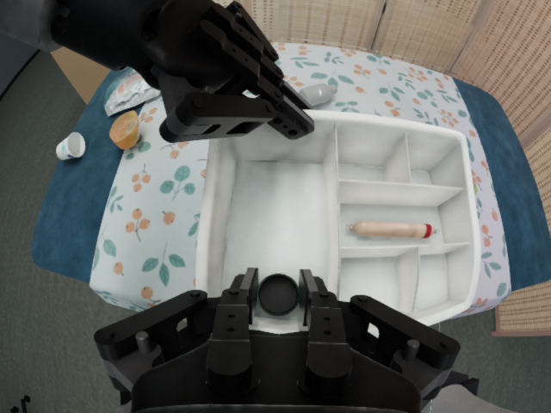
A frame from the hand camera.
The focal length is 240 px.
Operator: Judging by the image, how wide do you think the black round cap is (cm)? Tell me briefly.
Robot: About 2.9 cm across.
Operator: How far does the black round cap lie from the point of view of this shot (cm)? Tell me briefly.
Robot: The camera is 15.7 cm from the black round cap.
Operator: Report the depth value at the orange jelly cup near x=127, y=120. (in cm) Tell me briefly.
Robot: The depth is 42.4 cm.
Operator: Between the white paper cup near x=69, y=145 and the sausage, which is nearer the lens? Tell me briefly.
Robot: The sausage is nearer the lens.
